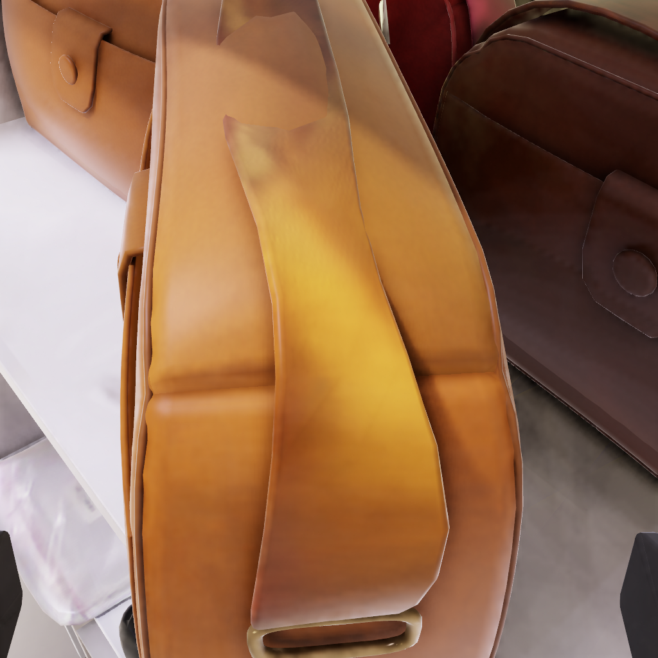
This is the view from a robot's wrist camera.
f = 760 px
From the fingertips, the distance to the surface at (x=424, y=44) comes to 31.6 centimetres.
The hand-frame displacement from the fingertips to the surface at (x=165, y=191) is 3.7 centimetres to the left, 3.0 centimetres up and 8.5 centimetres forward.
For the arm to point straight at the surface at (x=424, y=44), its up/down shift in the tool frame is 3.6 centimetres up.
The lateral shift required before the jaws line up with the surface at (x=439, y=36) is 5.2 centimetres to the right.
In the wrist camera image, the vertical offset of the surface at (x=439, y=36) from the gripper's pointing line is 4.0 centimetres up.
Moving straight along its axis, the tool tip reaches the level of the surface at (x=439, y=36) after 30.4 centimetres.
